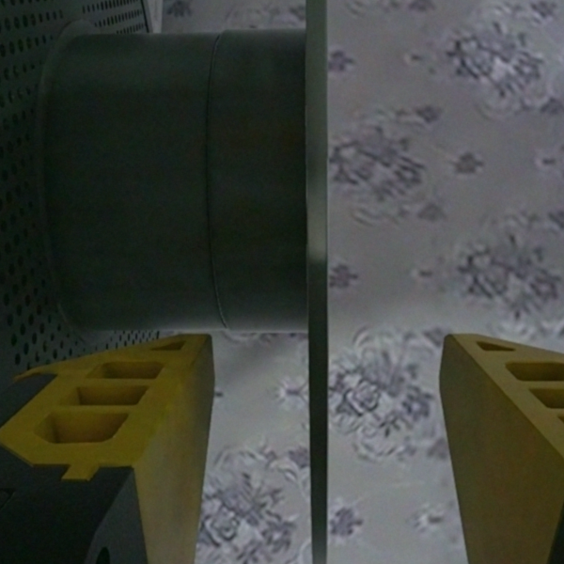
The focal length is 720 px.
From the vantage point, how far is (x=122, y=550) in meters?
0.077

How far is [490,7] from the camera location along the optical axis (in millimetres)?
383

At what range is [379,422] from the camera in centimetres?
34.2

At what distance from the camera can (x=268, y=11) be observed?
1.271ft

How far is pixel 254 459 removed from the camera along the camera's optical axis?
34.1cm

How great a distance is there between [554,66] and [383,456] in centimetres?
21.9

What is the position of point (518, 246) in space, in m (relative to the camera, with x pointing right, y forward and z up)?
(0.117, 0.356, 0.017)

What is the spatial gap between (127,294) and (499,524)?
10.3 cm

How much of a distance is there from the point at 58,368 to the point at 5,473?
3.8cm

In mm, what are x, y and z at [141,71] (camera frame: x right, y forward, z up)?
(-33, 168, 49)

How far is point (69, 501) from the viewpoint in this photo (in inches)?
2.84

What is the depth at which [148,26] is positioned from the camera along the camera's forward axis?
0.875 ft

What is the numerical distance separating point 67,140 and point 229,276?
1.88 inches

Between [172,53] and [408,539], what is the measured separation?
9.76 inches

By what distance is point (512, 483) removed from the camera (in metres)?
0.100

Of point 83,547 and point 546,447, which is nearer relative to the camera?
point 83,547

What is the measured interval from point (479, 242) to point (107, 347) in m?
0.210

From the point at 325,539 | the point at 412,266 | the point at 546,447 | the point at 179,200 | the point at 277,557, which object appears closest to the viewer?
the point at 546,447

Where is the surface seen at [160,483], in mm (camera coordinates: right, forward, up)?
(-16, 95, -26)

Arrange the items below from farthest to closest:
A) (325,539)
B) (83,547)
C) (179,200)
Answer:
(179,200)
(325,539)
(83,547)

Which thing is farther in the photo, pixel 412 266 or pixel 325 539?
pixel 412 266

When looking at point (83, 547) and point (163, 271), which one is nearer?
point (83, 547)

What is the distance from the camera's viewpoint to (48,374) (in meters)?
0.112
